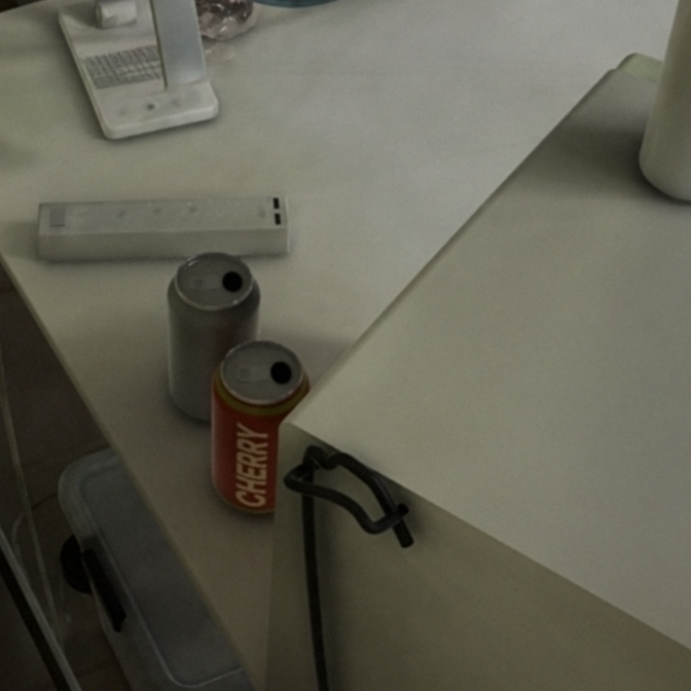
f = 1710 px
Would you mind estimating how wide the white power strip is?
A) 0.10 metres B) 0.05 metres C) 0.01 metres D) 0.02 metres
B
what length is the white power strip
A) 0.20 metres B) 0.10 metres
A
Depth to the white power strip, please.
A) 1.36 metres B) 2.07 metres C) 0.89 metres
A
